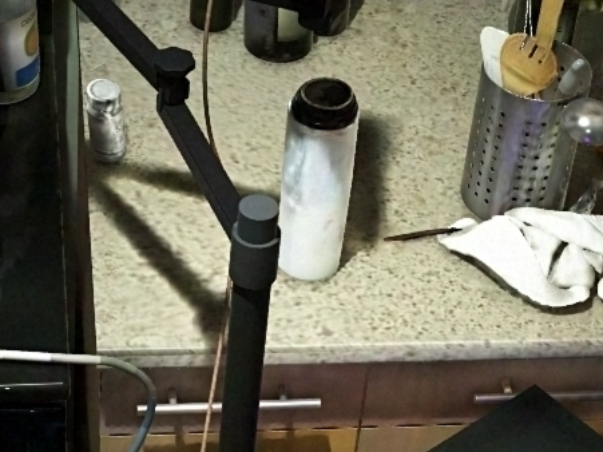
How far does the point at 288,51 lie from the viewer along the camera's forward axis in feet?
7.824

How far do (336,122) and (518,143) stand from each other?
0.818ft

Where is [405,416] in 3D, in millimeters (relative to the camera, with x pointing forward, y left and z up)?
(2165, -114, -208)

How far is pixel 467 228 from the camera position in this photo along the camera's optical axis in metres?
2.178

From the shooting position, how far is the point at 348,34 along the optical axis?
2.458 m

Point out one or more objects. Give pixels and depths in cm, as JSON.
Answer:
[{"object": "white cloth", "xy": [563, 252], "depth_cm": 209.7}, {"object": "steel ladle", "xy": [595, 114], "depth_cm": 204.9}, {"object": "wooden slotted spoon", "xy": [528, 70], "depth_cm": 203.6}, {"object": "white cylindrical container", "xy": [328, 165], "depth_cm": 199.6}]

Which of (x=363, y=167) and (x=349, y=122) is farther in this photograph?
(x=363, y=167)

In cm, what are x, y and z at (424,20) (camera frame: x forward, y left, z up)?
(249.4, -15.5, 25.8)

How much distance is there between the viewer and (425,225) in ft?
7.182

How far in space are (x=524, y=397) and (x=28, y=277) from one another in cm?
53.4

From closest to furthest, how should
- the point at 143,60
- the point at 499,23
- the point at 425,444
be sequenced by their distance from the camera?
the point at 143,60 → the point at 425,444 → the point at 499,23

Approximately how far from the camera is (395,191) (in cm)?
222.9

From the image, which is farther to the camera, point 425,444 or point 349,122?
point 425,444

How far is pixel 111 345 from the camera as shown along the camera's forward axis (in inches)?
78.88

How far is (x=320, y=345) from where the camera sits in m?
2.032

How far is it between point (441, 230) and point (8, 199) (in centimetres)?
47.1

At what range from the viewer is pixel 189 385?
2.092 meters

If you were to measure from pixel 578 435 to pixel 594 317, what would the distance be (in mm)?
128
